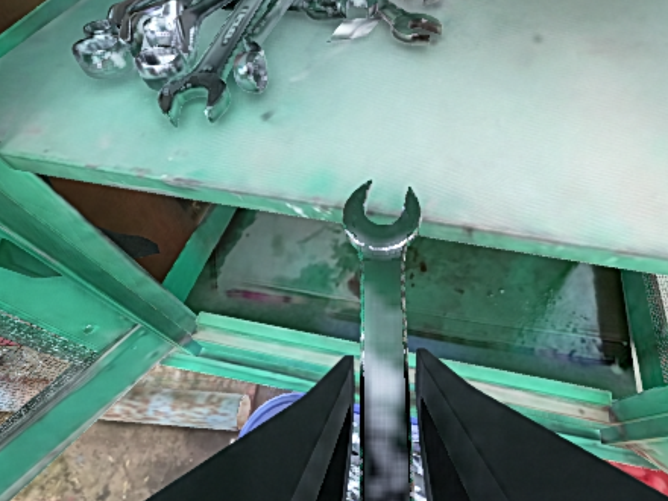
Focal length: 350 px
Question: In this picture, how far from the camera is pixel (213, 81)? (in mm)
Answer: Approx. 230 millimetres.

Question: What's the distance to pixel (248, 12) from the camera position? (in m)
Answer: Approx. 0.274 metres.

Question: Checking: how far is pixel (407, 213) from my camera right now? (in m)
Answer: Approx. 0.130 metres.

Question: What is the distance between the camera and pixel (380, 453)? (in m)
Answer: Approx. 0.094 metres.

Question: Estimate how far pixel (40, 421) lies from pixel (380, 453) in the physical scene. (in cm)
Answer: Approx. 38.5 centimetres.

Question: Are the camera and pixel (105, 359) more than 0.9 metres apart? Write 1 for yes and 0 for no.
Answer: 0

